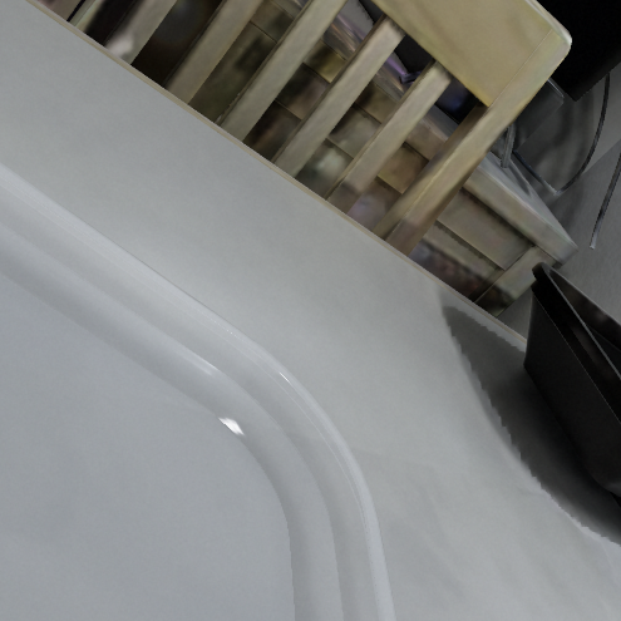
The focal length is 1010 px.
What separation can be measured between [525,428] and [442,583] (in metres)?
0.171

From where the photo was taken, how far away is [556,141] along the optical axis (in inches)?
50.28

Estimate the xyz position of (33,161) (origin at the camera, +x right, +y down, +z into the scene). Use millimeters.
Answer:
(-80, -43, 290)

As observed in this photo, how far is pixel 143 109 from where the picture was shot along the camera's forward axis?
0.387 meters

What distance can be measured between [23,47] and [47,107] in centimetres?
3.7

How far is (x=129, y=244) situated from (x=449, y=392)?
0.162 meters

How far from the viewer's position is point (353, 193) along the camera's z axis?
933 millimetres

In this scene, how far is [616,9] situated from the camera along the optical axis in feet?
3.259

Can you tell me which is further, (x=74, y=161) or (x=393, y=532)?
(x=74, y=161)

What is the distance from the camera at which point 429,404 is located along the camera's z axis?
378mm

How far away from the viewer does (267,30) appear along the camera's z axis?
0.906m

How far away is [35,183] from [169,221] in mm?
57

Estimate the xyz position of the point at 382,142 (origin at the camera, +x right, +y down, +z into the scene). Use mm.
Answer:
(65, -153, 917)

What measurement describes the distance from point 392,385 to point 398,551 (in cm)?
9.5

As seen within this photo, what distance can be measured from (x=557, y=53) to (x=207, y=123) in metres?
0.580

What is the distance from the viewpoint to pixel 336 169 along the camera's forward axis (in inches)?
40.84

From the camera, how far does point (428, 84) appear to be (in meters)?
0.907

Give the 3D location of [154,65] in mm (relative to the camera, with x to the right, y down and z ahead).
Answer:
(-218, -342, 1408)

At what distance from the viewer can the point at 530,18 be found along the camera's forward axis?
0.902m
